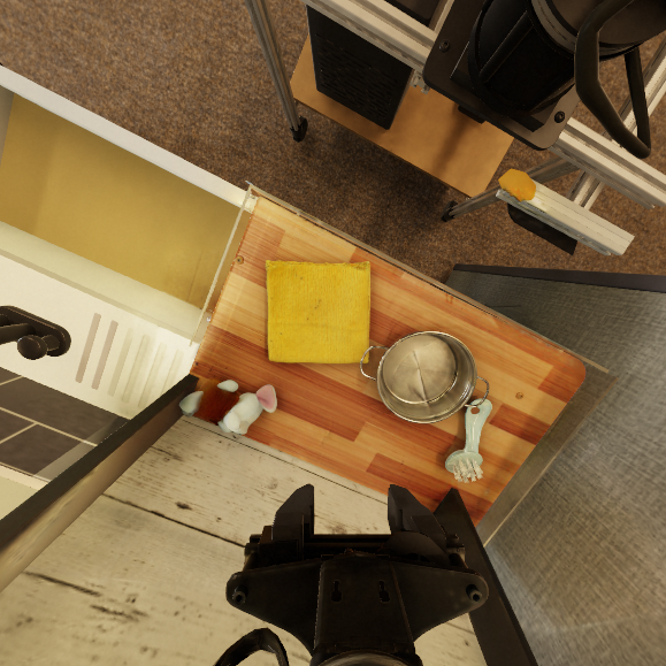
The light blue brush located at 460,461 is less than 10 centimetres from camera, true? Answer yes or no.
no
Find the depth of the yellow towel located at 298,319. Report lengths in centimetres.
28.9 centimetres
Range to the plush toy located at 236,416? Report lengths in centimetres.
29.2 centimetres
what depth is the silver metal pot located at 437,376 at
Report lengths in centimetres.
31.1 centimetres
